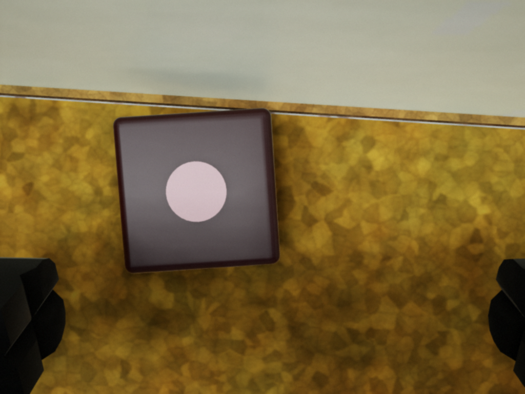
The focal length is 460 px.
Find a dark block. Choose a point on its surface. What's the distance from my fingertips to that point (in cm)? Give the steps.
Where the fingertips would meet: pixel (277, 288), depth ≈ 8.5 cm
Dark block: pixel (172, 220), depth ≈ 10.4 cm
Ahead = object depth - fingertip depth = 10.4 - 8.5 = 1.9 cm
Right of the fingertips ≈ -2.3 cm
Down from the fingertips ≈ -1.2 cm
Total distance = √(ahead² + right² + down²) = √(1.9² + (-2.3)² + (-1.2)²) = 3.2 cm
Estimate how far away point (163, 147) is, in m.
0.103
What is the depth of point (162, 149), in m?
0.103
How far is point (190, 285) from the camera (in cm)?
14.1
